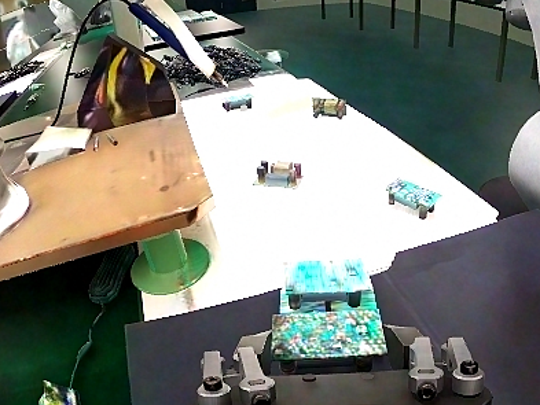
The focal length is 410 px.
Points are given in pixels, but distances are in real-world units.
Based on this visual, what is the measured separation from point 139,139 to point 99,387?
0.990ft

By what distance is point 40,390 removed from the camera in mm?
294

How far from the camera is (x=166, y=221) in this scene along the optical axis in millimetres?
338

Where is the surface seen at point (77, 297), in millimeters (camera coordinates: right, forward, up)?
(-204, 391, -95)

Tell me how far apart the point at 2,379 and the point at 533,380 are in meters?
0.45

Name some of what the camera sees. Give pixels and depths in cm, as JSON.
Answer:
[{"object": "teal circuit board", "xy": [312, 335], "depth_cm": 21.1}, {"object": "soldering iron", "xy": [190, 51], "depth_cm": 52.9}]

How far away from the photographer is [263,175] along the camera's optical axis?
1.726ft

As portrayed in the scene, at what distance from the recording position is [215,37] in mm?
1554

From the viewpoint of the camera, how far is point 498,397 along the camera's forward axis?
0.23 meters

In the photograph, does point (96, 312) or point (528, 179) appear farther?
point (528, 179)

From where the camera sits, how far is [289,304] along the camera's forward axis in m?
0.28

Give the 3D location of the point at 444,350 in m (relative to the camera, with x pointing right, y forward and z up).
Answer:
(0.069, 0.145, -0.059)

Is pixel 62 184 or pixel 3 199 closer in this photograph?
pixel 3 199

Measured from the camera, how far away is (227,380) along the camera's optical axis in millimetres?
153

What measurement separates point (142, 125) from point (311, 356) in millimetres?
427

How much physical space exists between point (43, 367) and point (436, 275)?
367mm

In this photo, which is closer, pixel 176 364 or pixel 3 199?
pixel 176 364

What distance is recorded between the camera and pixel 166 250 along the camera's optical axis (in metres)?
0.38
